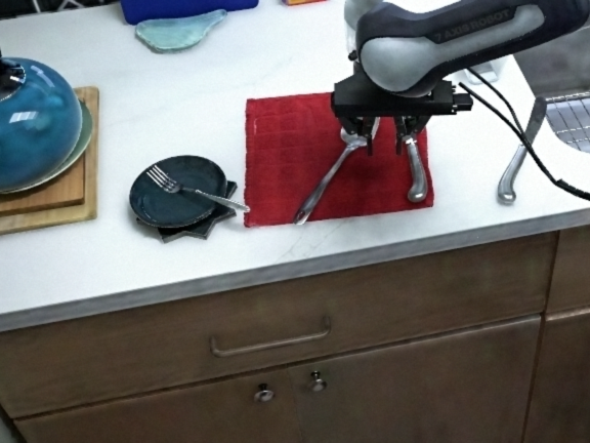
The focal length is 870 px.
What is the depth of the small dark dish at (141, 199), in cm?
114.2
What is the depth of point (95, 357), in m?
1.19
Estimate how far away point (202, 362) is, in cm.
124.7
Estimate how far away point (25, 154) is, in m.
1.11
